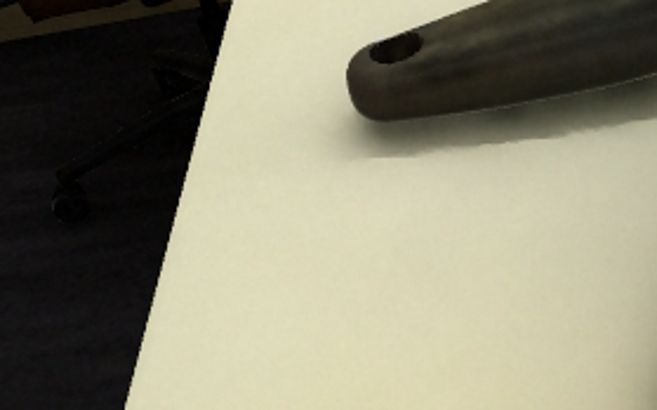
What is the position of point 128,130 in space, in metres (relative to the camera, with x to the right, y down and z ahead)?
(-0.332, -0.123, 1.555)

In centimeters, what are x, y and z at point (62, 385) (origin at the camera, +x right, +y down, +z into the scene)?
(-37.1, 25.1, 129.7)

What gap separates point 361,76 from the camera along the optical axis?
24.7 cm

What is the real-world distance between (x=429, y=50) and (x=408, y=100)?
0.014 meters

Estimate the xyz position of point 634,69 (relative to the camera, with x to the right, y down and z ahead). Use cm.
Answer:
(7.6, -3.4, 23.7)

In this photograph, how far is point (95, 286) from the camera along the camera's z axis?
145.3 centimetres

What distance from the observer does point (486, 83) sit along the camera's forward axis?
9.45 inches

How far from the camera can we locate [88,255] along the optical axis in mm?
1520

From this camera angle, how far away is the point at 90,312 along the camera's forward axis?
4.616 ft

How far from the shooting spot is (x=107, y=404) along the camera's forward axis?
4.102 ft

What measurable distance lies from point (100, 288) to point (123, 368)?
192 millimetres

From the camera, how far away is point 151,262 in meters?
1.468

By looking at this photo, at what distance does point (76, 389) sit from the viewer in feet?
4.212

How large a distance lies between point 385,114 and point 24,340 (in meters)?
1.254

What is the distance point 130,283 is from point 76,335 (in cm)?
11.7

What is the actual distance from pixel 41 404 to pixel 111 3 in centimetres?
55.0

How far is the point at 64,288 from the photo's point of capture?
1466 mm
